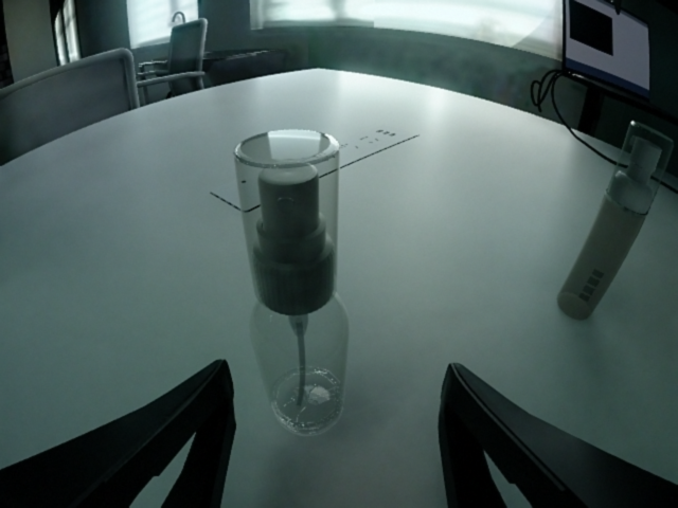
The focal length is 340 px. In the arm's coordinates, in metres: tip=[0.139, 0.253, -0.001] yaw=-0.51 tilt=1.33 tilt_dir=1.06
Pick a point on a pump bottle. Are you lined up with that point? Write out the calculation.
Pump bottle: at (590, 261)
Spot straight below the gripper: (333, 445)
Gap right in the picture: about 0.148 m
Gap up in the picture: about 0.075 m
Picture right, in the arm's axes = (cos(yaw), sin(yaw)) = (cos(-0.51), sin(-0.51)) = (0.873, -0.488)
Picture up, in the arm's axes = (-sin(yaw), cos(yaw)) = (0.488, 0.873)
Move = gap right * picture right + gap up * picture up = 0.148 * (0.873, -0.488) + 0.075 * (0.488, 0.873) = (0.166, -0.007) m
Target = tip + move = (0.139, 0.253) + (0.166, -0.007) = (0.305, 0.246) m
Distance to move = sqrt(0.166^2 + (-0.007)^2) = 0.166 m
Lined up (within 0.02 m)? 0.166 >= 0.02, so no
